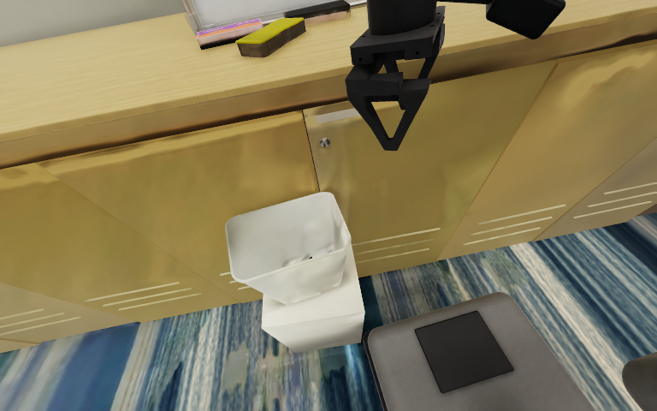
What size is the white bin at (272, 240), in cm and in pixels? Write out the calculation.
Physical size ≈ 23.1 cm
Edge pixels: (230, 269), (350, 235)
Size in the image = √((350 - 230)² + (269 - 235)²) = 125 px
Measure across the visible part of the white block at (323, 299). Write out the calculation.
Physical size ≈ 24.1 cm
Edge pixels: (262, 311), (360, 292)
Size in the image = √((360 - 262)² + (311 - 292)²) = 100 px
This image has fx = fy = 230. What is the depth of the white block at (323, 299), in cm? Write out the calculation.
Distance = focal length × physical size / size in the image = 230 × 24.1 / 100 = 55.4 cm
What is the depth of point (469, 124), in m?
0.436
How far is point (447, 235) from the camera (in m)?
0.794
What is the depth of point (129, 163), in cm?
37.6
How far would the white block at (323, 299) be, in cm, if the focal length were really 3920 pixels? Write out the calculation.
Distance = focal length × physical size / size in the image = 3920 × 24.1 / 100 = 944.7 cm
